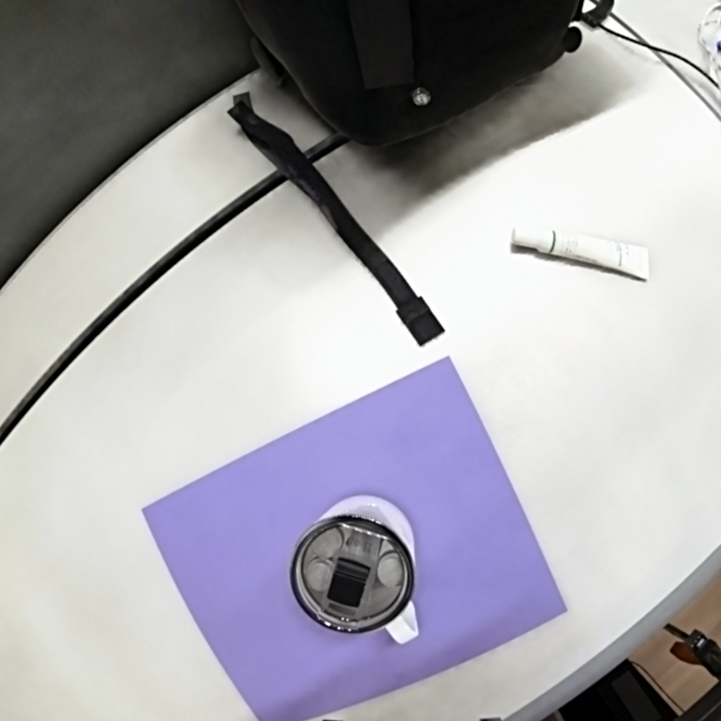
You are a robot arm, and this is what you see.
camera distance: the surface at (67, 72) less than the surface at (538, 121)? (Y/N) Y
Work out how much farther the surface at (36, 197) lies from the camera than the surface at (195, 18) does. About 56 mm
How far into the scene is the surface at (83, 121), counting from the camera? About 393 mm
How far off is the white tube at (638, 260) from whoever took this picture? About 384 mm
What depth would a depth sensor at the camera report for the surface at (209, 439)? About 408 mm
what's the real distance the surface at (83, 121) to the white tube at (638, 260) About 588 mm
